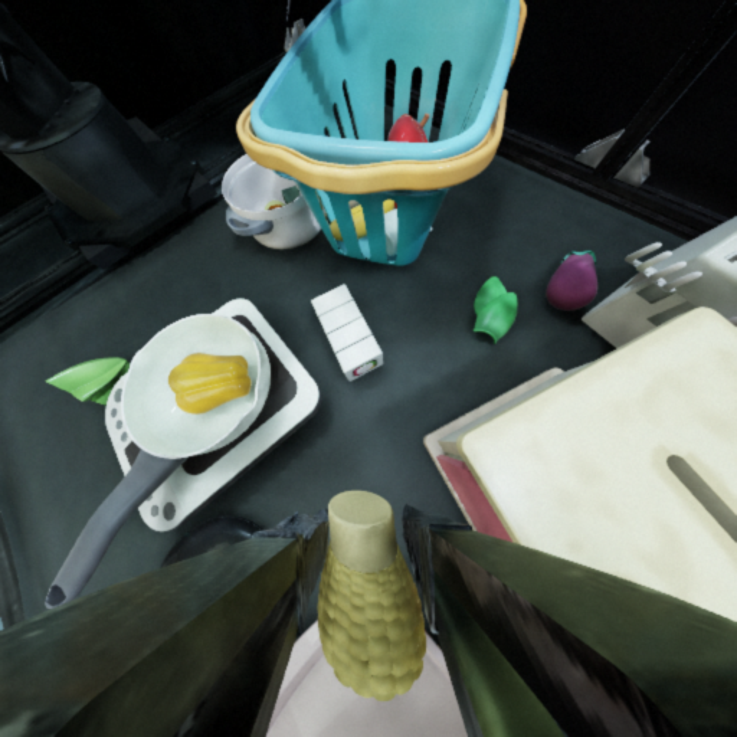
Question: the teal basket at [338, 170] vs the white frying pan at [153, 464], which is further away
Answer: The white frying pan is more distant.

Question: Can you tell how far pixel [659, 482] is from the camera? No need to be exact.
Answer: It's about 3 inches away.

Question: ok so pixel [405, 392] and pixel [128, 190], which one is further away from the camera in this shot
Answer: Looks like pixel [128, 190].

